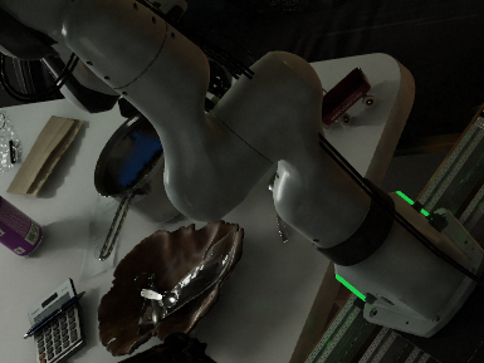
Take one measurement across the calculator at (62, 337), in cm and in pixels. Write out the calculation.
True size ≈ 10.3 cm
Edges: (36, 358), (84, 321)
Apparent size = √((84 - 36)² + (358 - 321)²) = 61 px
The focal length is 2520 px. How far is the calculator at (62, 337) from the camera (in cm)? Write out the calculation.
Distance from the camera = focal length × true size / apparent size = 2520 × 10.3 / 61 = 425.5 cm
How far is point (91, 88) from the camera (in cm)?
357.9
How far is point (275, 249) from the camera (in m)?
3.846
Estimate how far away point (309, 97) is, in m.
3.264
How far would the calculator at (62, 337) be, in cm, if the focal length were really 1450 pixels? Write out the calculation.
Distance from the camera = focal length × true size / apparent size = 1450 × 10.3 / 61 = 244.8 cm
